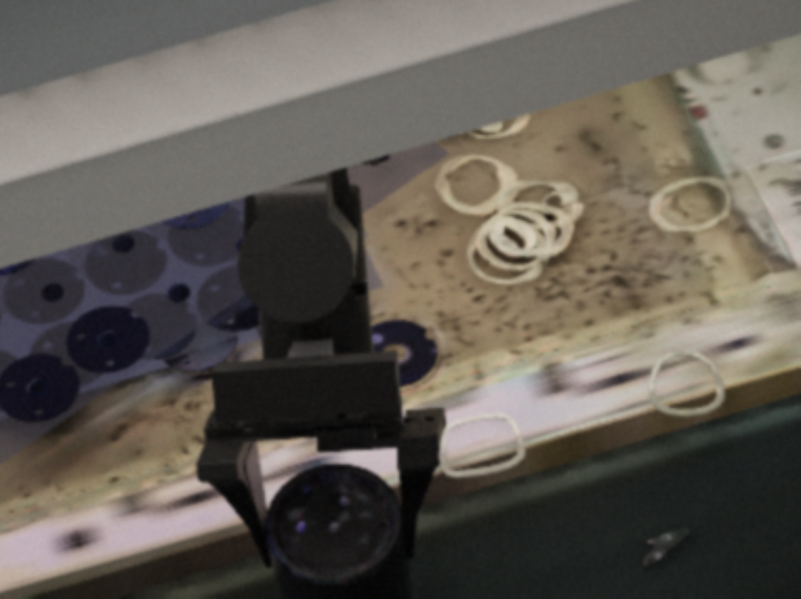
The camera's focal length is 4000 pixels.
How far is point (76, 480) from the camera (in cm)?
223.7
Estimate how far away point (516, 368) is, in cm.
224.9
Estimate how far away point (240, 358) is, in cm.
227.9
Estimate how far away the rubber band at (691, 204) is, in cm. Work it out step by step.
True size ~ 4.7 cm
Edges: (649, 204), (731, 204)
Size in the image = 731 - 649 = 82 px
Distance = focal length * true size / size in the image = 4000 * 4.7 / 82 = 229.3 cm
